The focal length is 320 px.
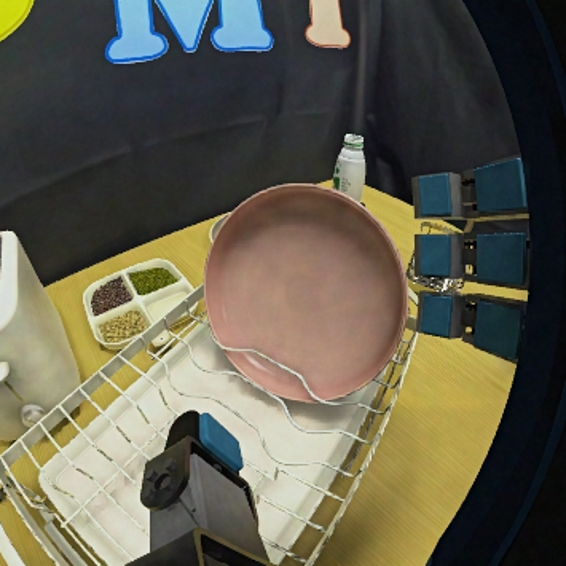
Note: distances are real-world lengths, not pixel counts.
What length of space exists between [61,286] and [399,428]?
1.903ft

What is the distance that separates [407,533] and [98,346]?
44.4 cm

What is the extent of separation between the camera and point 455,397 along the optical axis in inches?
14.01

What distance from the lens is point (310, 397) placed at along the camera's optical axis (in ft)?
0.98

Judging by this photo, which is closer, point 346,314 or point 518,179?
point 518,179

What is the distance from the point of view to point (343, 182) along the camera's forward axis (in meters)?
0.61

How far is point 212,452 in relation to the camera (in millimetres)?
95

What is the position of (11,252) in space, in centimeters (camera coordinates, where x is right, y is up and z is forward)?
(-31.2, 3.7, 27.0)

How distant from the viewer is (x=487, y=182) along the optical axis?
0.13m

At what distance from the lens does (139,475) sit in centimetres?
24.7

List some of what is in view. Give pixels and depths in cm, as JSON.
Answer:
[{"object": "dish rack", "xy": [11, 458], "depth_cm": 17.7}, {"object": "plate", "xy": [308, 267], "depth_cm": 30.9}]

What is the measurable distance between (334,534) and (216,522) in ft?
0.83

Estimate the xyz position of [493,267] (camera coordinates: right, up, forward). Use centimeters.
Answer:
(10.0, 0.8, 12.7)

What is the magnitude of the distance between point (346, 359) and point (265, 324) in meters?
0.10

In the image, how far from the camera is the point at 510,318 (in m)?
0.12

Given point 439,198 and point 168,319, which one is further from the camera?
point 168,319

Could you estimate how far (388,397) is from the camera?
0.36 m

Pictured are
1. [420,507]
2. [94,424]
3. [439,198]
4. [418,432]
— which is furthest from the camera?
[418,432]
